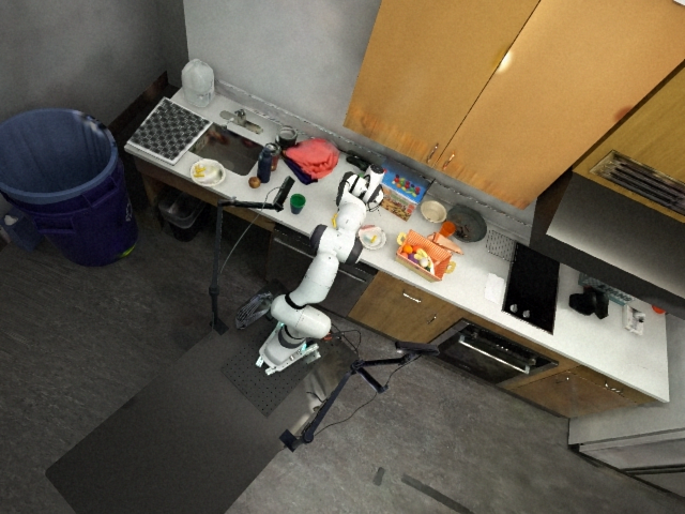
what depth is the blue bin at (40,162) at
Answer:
2.40 meters.
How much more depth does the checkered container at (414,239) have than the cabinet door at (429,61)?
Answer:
0.73 meters.
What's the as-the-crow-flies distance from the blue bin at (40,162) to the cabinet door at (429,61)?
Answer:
2.23 meters.
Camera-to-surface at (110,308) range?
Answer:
2.63 meters.
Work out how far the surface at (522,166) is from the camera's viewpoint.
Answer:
1.73 meters.
